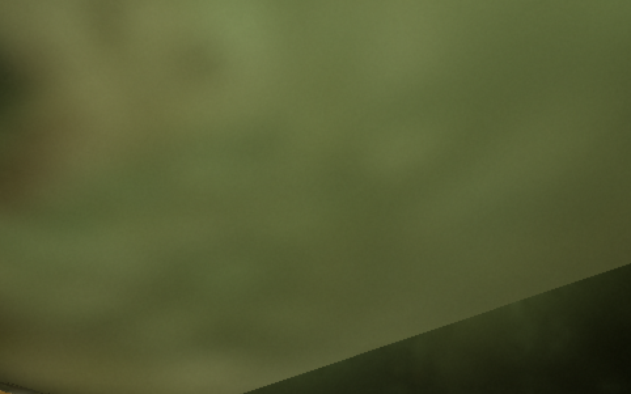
Q1. Estimate the distance between the camera and the spot at (25,377). I need it in feet.
A1. 5.7 ft.

Q2. Find which of the spot at (75,139) and the spot at (331,183) lies farther from the camera.
A2. The spot at (331,183).

Q3. Which is the more faraway one, the spot at (81,145) or the spot at (236,360)?
A3. The spot at (236,360).

Q4. between the spot at (526,128) and the spot at (316,334) which is further from camera
A4. The spot at (316,334).

Q5. Measure how far the spot at (331,183) and the spot at (81,145) are from each other. I need it in feet.
A5. 1.9 ft.

